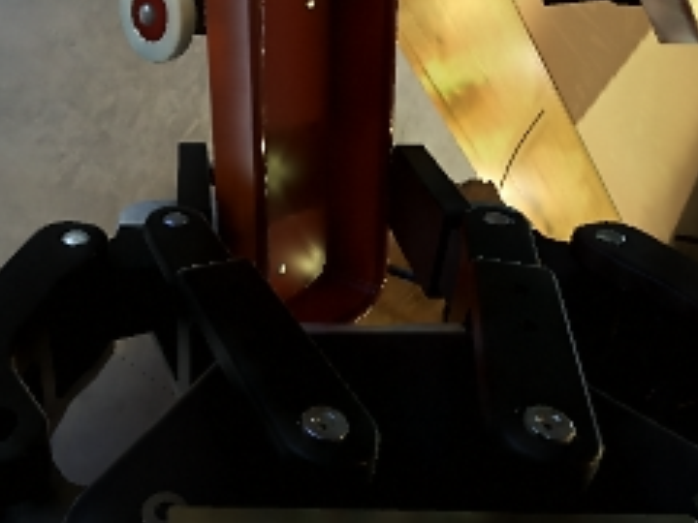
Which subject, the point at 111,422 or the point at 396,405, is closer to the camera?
the point at 396,405

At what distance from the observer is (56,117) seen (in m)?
0.25

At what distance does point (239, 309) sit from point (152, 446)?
22 mm

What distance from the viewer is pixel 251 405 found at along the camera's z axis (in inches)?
3.23

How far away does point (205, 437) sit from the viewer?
0.269ft

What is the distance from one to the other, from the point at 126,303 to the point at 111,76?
6.78 inches

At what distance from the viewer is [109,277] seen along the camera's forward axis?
112 mm

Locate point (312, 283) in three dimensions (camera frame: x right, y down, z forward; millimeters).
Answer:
(-11, 5, 185)

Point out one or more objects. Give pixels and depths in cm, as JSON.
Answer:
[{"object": "red toy wagon", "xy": [271, 33], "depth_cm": 14.5}]

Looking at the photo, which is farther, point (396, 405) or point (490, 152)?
point (490, 152)

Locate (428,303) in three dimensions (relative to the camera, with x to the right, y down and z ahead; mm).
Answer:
(43, 23, 420)

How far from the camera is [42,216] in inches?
9.97

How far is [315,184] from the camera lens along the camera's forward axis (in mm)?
174

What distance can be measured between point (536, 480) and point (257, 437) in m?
0.03

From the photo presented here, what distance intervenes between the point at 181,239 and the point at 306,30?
6.8cm

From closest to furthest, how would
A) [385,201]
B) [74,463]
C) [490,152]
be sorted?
1. [385,201]
2. [74,463]
3. [490,152]

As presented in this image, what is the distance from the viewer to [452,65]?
1.61 metres

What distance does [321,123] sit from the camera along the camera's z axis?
16.9cm
